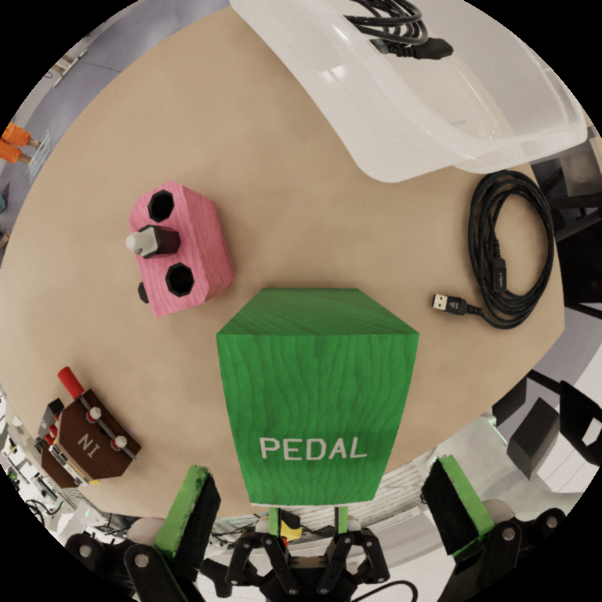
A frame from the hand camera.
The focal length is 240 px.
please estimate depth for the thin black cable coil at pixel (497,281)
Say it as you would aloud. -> one hundred sixty-two millimetres
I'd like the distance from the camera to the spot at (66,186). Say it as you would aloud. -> one hundred fifty-two millimetres
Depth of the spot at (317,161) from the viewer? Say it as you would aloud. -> one hundred fifty-seven millimetres
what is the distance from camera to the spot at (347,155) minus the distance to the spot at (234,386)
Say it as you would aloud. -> seventy-four millimetres
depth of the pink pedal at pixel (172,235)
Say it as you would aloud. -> one hundred nine millimetres
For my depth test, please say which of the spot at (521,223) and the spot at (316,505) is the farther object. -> the spot at (521,223)
